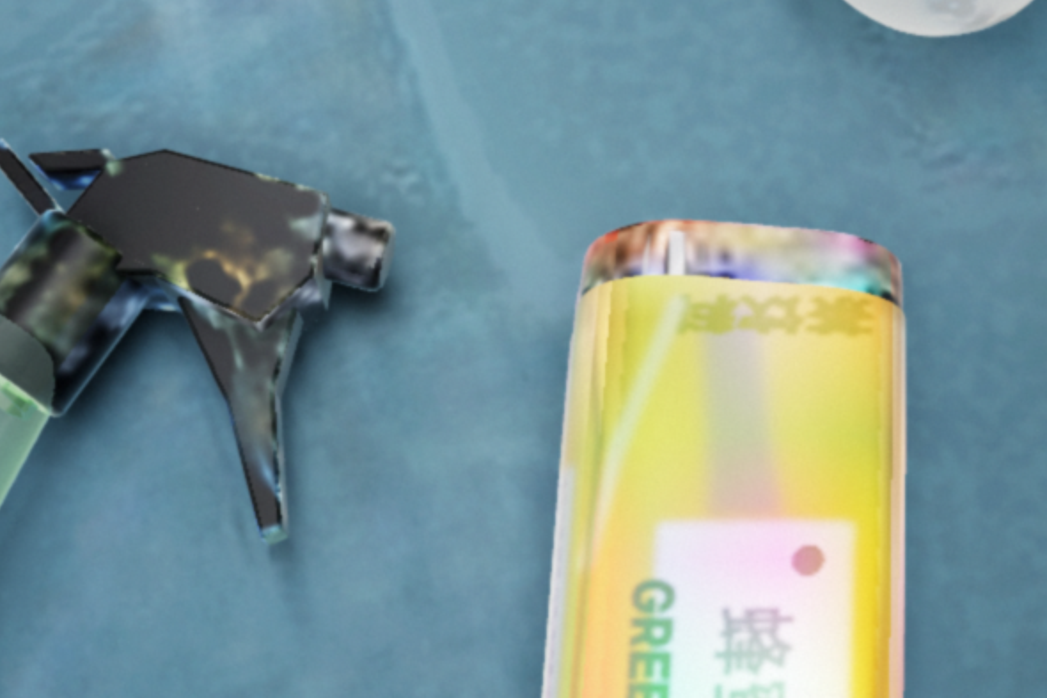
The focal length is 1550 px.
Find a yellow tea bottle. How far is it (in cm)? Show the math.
Pixel: (726, 517)
Opposite edges: (546, 632), (903, 639)
Size in pixels = sqrt((903 - 546)**2 + (639 - 632)**2) = 357 px
Real size ~ 6.1 cm
Depth = focal length * real size / size in pixels = 1550 * 6.1 / 357 = 26.5 cm
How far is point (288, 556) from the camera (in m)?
0.327
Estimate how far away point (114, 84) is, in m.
0.355
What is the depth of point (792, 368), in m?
0.271
